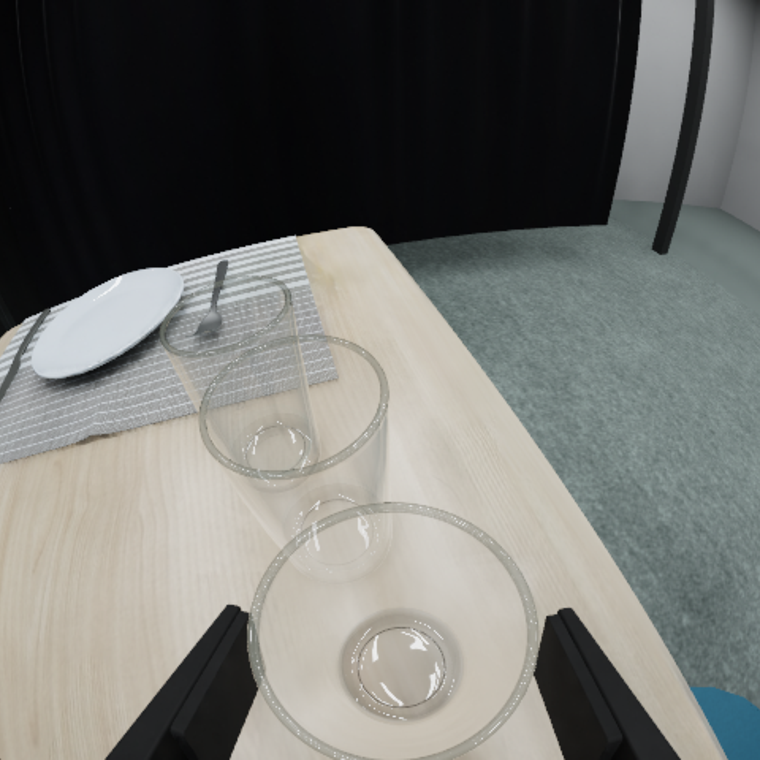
**Question:** Which one are the fingertips closer to: the white round plate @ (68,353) or the clear glass tumbler @ (300,420)? Tell me briefly.
**Answer:** My pick is the clear glass tumbler.

**Question:** Which is closer to the hand's fingertips, pixel (97,434) or pixel (553,594)? Tell me briefly.
**Answer:** Pixel (553,594), it's closer.

**Question:** Should the jaws be shifted right to match up with pixel (48,559)? Write 1 for yes and 0 for no.
**Answer:** 0

**Question:** Distance from the jaw tips to pixel (48,559) along the approach axis? (Unit: centimetres) Tell me briefly.
**Answer:** Approx. 7.6 cm.

